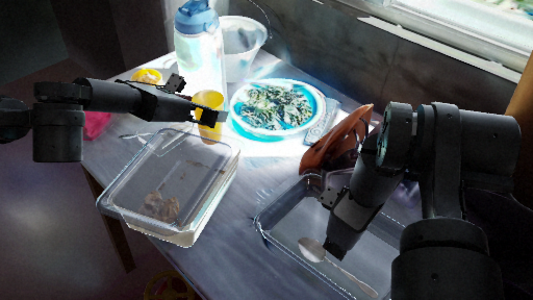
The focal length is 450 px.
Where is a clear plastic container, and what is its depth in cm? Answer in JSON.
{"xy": [167, 195], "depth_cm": 83.7}
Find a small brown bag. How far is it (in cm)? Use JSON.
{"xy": [333, 147], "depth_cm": 87.8}
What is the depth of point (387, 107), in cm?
38.9
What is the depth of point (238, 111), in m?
1.132
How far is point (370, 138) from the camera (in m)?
0.431
